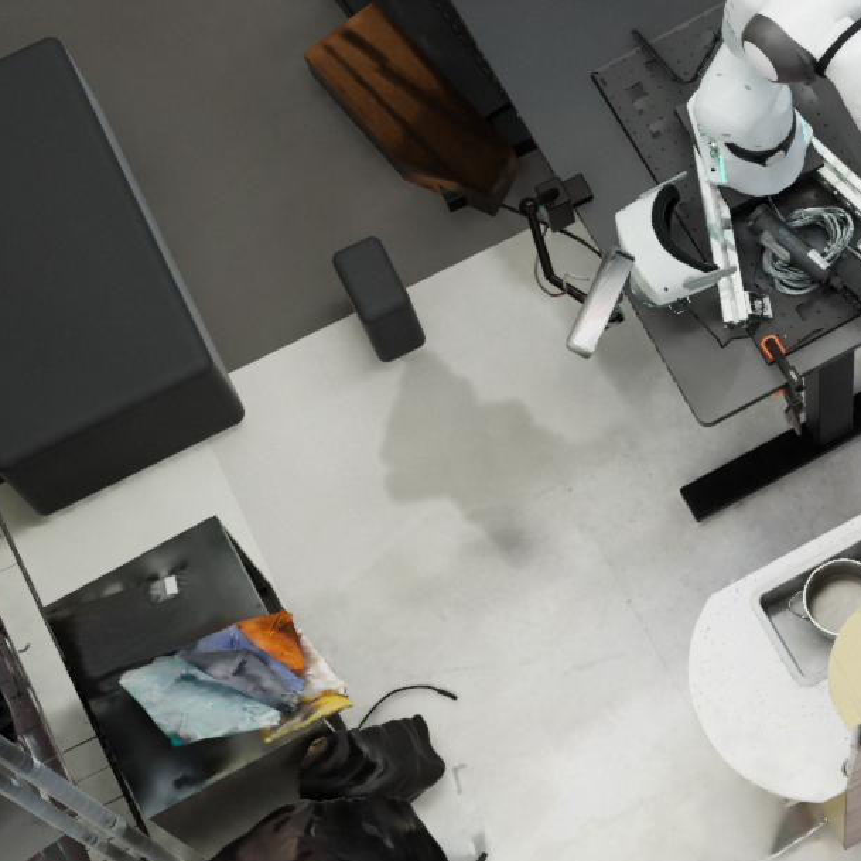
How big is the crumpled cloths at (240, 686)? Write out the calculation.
True size: about 29.4 cm
Edge pixels: (155, 722), (320, 653)
Size in the image = sqrt((320 - 155)^2 + (722 - 653)^2) = 179 px
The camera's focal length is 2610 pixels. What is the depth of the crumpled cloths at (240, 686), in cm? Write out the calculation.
Distance = focal length * true size / size in the image = 2610 * 29.4 / 179 = 428.7 cm
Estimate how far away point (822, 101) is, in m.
4.32
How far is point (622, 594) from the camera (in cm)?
483.4
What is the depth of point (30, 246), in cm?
476.4
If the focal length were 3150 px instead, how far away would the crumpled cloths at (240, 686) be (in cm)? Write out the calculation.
Distance = focal length * true size / size in the image = 3150 * 29.4 / 179 = 517.4 cm
